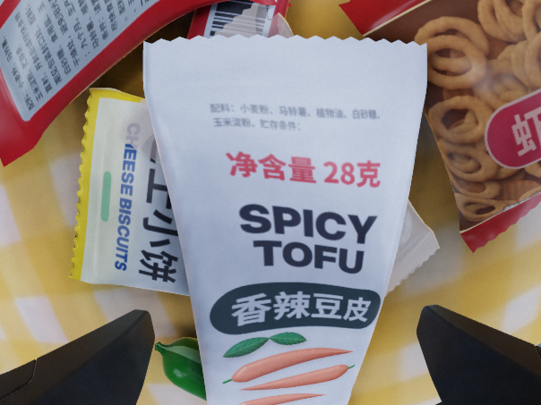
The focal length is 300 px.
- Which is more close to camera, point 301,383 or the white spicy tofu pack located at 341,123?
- the white spicy tofu pack located at 341,123
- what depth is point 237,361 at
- 7.6 centimetres
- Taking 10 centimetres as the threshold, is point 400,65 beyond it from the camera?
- no
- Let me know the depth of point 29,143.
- 6.7 centimetres
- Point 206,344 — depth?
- 7.3 centimetres
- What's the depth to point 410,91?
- 5.9 centimetres
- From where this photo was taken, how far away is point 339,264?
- 6.8 centimetres
